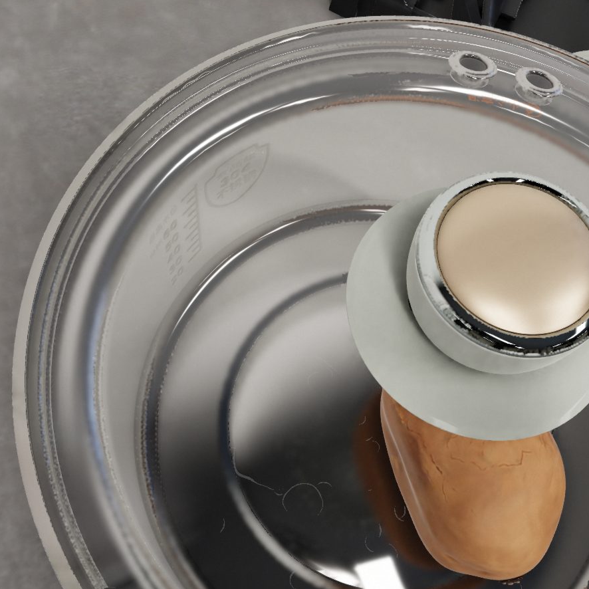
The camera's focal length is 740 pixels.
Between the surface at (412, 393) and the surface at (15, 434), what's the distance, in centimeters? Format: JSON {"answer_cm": 9.9}
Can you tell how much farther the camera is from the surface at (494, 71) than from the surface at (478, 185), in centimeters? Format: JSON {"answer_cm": 6.6}
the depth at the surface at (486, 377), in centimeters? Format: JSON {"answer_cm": 17.4}
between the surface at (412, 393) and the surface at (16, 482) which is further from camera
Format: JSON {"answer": "surface at (16, 482)"}
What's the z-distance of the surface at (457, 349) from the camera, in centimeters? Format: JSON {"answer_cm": 16.1}
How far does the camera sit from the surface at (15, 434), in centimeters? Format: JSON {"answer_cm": 18.8}
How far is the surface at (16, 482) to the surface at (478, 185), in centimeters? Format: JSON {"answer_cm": 24.2}
